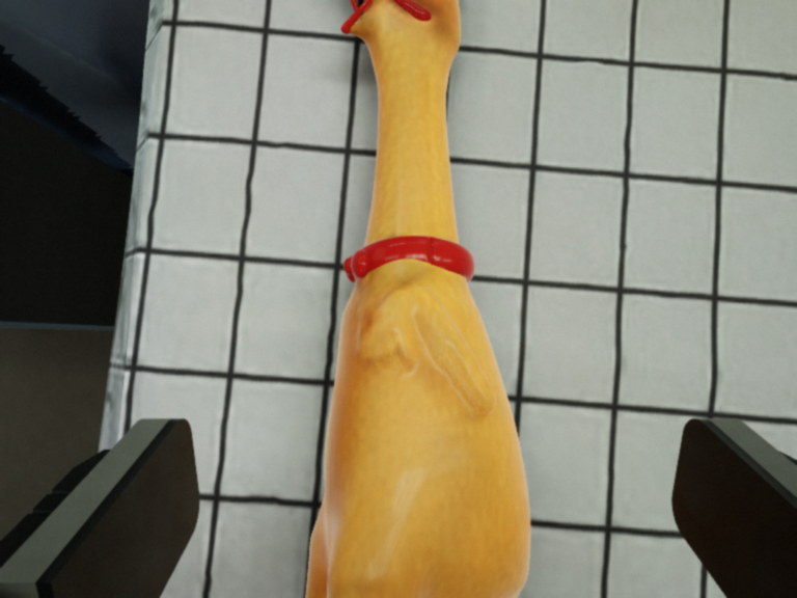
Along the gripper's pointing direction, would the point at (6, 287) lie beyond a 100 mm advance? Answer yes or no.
Yes
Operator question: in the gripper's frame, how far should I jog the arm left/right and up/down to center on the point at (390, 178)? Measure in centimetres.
0.9 to the left and 4.3 up
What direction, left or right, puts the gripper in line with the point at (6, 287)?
left
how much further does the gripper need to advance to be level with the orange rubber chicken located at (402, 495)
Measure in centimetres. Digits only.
2.6
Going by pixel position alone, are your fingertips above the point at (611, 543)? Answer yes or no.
Yes
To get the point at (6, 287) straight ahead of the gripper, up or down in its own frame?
down
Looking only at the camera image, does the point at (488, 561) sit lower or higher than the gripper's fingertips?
Lower
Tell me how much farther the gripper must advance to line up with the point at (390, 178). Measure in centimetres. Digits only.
9.4
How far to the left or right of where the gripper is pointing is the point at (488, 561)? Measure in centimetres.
1.7 to the right
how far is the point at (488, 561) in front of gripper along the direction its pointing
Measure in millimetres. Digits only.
30
